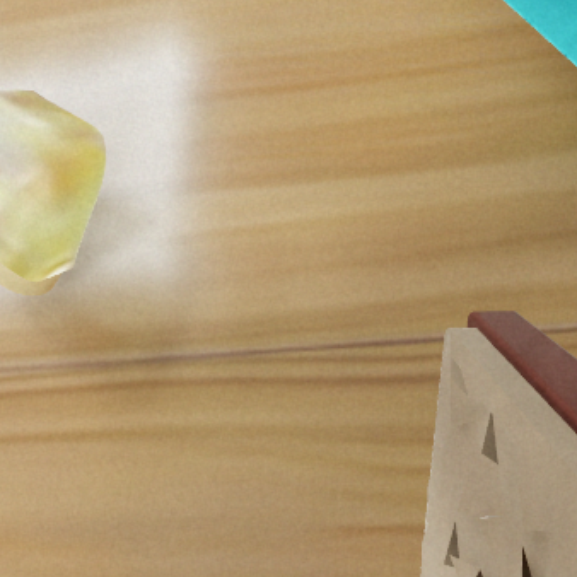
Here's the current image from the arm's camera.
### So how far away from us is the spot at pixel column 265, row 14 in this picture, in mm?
Approx. 314 millimeters.

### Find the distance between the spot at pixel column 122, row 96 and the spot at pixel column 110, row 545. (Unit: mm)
Approx. 148 millimeters.

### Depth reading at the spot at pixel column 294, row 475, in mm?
Approx. 240 millimeters.

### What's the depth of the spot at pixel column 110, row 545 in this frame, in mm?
Approx. 245 millimeters.

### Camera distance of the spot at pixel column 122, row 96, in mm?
Approx. 316 millimeters.

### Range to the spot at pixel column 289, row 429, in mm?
Approx. 246 millimeters.

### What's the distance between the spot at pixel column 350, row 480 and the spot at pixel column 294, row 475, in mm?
Approx. 14 millimeters.

